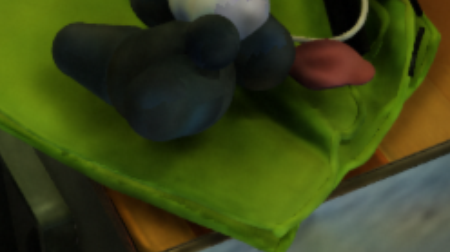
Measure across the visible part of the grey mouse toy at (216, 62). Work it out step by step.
Real size ~ 8.9 cm
Endpoints: (54, 62), (369, 62)
Apparent size = 369 - 54 = 315 px
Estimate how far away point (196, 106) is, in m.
0.385
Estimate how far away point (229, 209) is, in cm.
40.4
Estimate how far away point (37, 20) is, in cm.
45.2
